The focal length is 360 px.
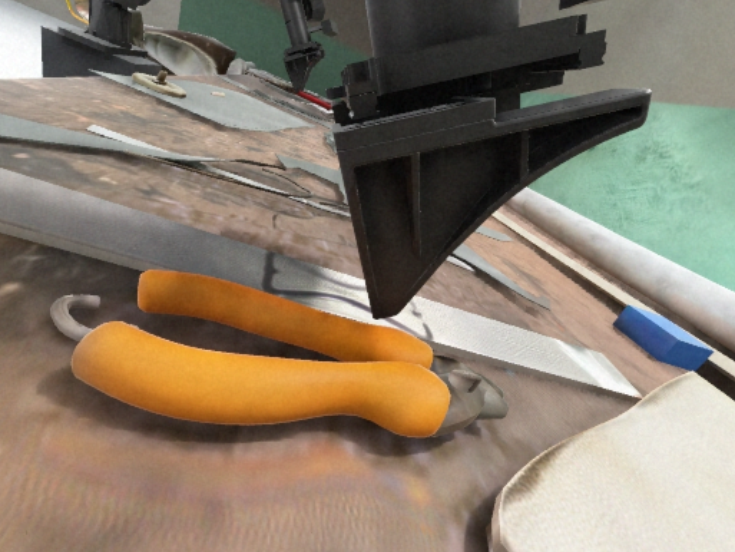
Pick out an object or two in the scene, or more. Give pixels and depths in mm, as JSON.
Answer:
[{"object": "gray sheet", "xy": [231, 109], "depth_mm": 605}, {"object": "orange pliers", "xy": [219, 387], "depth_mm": 98}, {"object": "long white roll", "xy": [684, 288], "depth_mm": 540}, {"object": "large forked gray offcut", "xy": [495, 274], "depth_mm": 347}]

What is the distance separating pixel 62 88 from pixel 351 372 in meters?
0.424

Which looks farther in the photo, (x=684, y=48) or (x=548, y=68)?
(x=684, y=48)

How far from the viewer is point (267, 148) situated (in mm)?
476

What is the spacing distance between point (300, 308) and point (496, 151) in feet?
0.311

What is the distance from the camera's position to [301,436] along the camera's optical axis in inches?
4.53

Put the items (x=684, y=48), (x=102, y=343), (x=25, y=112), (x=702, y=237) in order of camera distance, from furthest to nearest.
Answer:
(x=684, y=48) > (x=702, y=237) > (x=25, y=112) > (x=102, y=343)

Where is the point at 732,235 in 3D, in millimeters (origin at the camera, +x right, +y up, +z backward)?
(653, 69, -649)

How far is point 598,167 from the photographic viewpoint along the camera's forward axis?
0.974m

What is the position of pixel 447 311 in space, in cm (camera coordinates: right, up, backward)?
(5.1, -2.4, -22.9)

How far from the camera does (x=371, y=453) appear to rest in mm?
120

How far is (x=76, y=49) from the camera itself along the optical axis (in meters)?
0.641

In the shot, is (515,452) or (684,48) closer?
(515,452)

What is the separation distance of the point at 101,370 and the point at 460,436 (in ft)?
0.416

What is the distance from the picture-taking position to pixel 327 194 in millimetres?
394

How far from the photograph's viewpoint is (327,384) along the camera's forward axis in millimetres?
113

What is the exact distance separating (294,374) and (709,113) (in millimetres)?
1029

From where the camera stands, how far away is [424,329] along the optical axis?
0.199m
